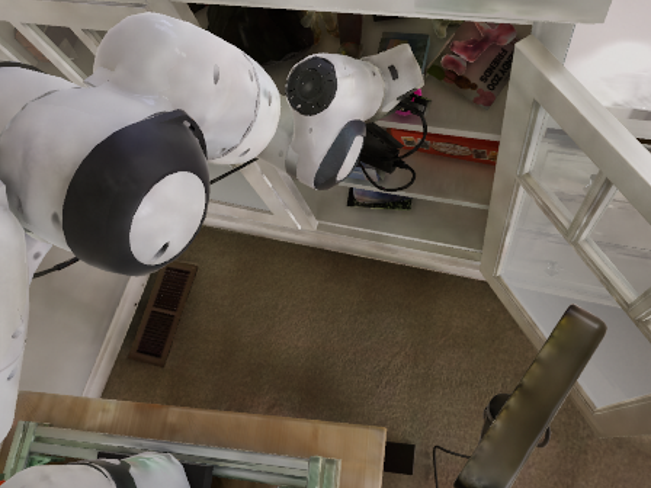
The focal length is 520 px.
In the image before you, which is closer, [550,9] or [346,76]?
[550,9]

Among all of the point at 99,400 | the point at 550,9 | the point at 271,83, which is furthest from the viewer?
the point at 99,400

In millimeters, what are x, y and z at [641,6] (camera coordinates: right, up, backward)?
(434, 326, -718)

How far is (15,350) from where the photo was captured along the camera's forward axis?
0.353m

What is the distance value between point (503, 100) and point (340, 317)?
834 millimetres

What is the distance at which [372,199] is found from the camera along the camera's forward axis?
1513mm

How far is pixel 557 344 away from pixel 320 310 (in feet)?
3.917

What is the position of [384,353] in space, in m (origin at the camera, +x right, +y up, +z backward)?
(0.168, -0.312, -1.486)

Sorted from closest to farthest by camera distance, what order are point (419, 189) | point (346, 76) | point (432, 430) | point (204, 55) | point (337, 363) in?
point (204, 55), point (346, 76), point (419, 189), point (432, 430), point (337, 363)

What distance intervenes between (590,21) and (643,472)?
115.7 centimetres

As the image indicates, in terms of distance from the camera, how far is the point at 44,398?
879 mm

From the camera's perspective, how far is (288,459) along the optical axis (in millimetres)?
717

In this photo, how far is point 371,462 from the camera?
2.380 ft

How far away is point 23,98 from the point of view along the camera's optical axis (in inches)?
13.50

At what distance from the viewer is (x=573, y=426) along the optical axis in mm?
1315

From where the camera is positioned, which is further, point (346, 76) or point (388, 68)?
point (388, 68)

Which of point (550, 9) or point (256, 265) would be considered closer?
point (550, 9)

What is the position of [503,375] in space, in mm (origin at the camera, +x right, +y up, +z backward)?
(477, -352, -1395)

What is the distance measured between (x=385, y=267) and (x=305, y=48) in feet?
2.515

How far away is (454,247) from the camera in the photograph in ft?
4.741

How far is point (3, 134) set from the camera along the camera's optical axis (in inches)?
13.14

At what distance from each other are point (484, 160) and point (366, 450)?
71.7 centimetres

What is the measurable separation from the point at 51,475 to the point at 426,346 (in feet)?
3.597
